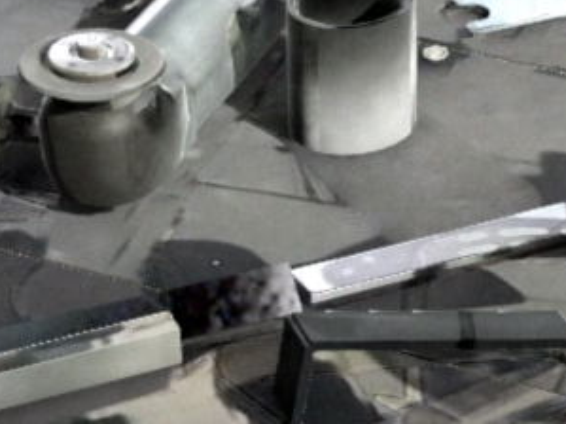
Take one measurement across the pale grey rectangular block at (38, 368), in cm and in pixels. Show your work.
True span ~ 2.4 cm
Edges: (32, 344), (45, 397)
Span in pixels = sqrt((45 - 32)**2 + (397 - 344)**2) = 55 px
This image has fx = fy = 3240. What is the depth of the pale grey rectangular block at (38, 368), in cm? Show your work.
Depth = focal length * true span / span in pixels = 3240 * 2.4 / 55 = 141.4 cm
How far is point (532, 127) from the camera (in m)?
1.66
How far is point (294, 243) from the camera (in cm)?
157.1
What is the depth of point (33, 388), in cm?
145.9
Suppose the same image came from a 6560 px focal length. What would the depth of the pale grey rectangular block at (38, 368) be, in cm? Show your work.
Depth = focal length * true span / span in pixels = 6560 * 2.4 / 55 = 286.3 cm
